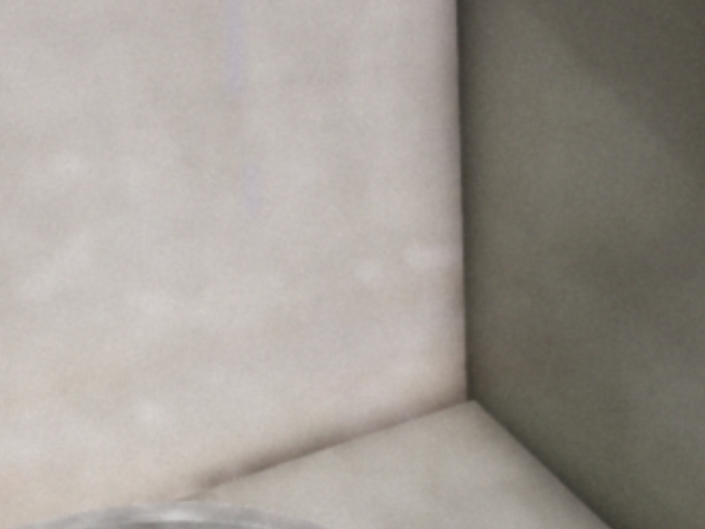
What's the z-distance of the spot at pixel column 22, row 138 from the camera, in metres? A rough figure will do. 0.25 metres
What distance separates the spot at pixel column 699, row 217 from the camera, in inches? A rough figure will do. 8 inches
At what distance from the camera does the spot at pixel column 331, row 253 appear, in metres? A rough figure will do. 0.29 metres
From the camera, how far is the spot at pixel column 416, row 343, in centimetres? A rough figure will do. 31 centimetres
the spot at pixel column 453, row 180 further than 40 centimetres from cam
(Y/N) N
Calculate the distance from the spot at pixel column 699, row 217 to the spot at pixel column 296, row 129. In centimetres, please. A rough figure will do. 12 centimetres
